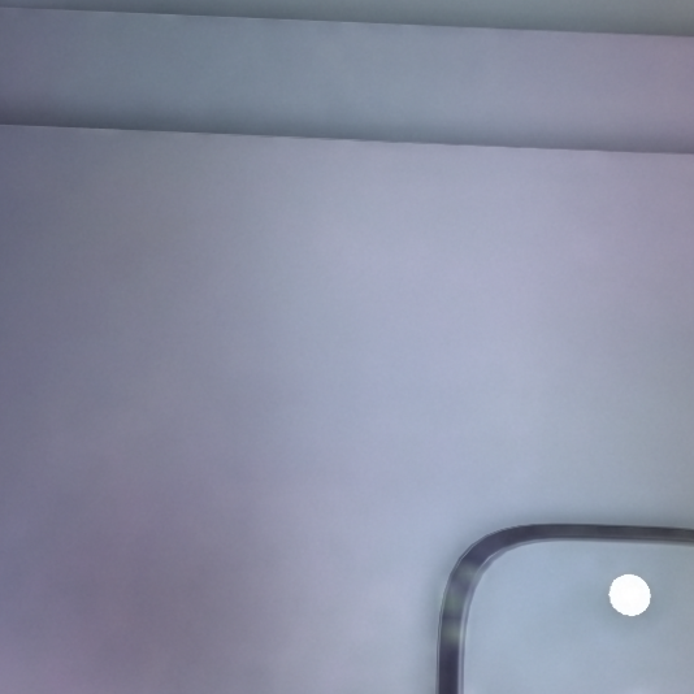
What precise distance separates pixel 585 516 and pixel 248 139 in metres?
0.107

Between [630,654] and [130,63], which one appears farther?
[130,63]

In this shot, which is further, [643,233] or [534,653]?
[643,233]

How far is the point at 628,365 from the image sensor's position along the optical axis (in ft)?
0.789

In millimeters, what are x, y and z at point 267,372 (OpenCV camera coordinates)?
(-17, 5, 232)

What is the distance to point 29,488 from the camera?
0.221 meters

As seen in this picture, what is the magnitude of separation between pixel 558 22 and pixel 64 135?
0.124m

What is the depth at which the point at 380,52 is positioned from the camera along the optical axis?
0.266 meters

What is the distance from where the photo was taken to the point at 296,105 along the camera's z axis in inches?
10.28

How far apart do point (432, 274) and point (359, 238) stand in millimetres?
17

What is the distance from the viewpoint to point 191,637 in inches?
8.56

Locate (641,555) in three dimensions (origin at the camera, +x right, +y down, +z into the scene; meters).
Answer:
(0.058, 0.042, 0.225)

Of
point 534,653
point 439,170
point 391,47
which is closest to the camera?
point 534,653

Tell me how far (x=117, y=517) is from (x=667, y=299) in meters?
0.125

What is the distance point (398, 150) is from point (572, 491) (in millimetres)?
82

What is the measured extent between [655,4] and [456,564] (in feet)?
0.493

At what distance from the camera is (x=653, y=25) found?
0.935 feet

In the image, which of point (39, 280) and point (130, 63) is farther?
point (130, 63)

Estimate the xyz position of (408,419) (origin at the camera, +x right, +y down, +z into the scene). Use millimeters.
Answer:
(13, 15, 233)

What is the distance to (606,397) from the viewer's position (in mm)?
238

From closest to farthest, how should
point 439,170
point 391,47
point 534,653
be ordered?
point 534,653
point 439,170
point 391,47

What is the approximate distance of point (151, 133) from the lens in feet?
0.792

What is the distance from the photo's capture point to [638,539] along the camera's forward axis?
226 mm
